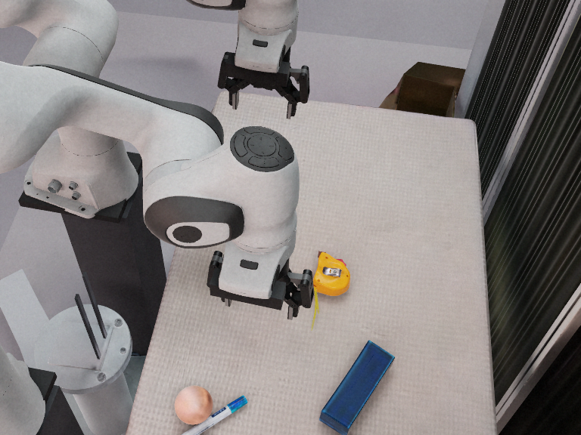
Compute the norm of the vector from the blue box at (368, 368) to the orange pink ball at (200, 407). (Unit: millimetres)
284 mm
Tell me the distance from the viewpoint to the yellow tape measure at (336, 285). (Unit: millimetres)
1309 mm
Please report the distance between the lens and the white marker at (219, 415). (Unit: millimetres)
1172 mm
